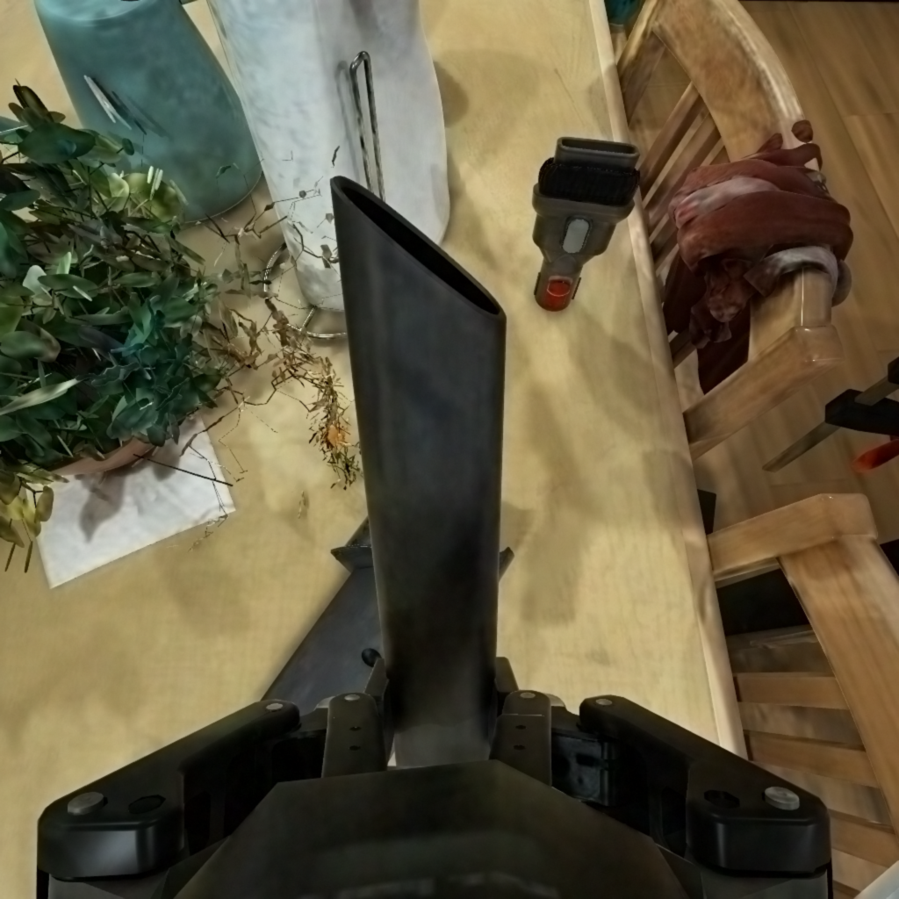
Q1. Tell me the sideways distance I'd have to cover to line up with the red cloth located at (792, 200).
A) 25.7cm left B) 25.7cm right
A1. B

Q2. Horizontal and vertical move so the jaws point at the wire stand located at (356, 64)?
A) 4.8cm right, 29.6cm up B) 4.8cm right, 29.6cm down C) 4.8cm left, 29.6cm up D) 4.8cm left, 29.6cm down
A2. C

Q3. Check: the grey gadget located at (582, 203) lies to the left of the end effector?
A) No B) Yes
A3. A

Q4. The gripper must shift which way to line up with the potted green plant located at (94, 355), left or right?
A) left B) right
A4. A

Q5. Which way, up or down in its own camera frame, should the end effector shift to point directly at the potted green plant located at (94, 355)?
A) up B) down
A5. A

